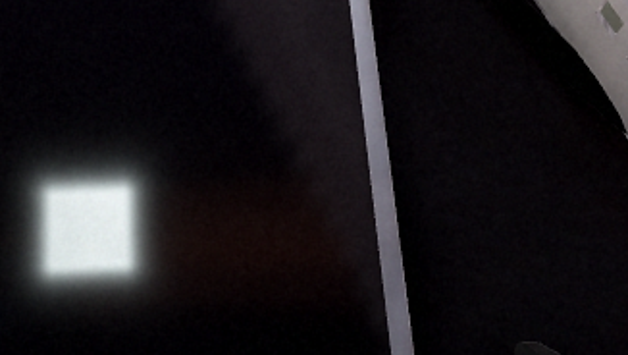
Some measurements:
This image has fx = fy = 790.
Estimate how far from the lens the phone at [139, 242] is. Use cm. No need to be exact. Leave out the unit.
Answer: 14
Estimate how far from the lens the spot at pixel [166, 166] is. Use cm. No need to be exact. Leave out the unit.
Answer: 14
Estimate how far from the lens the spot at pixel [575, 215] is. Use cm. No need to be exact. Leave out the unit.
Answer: 16
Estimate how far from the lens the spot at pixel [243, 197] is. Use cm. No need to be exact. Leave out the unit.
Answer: 14
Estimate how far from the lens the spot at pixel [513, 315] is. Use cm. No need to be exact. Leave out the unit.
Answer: 15
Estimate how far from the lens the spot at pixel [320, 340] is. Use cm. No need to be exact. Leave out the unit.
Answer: 14
